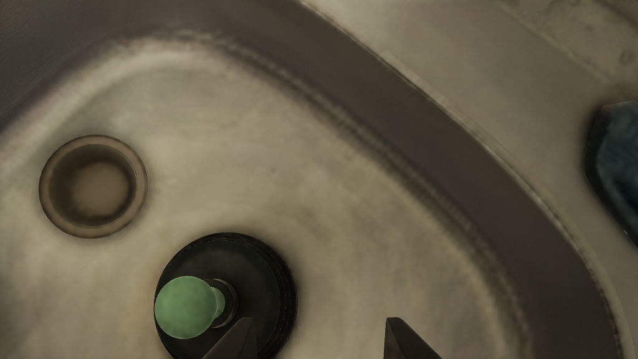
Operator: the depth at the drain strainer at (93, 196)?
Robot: 0.365 m
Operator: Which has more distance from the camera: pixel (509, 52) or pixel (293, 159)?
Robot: pixel (293, 159)
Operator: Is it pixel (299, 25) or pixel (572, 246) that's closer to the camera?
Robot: pixel (572, 246)
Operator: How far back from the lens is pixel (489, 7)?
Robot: 0.289 m
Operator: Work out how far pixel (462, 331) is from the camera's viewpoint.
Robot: 0.347 m
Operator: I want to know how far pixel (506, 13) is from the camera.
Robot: 0.289 m
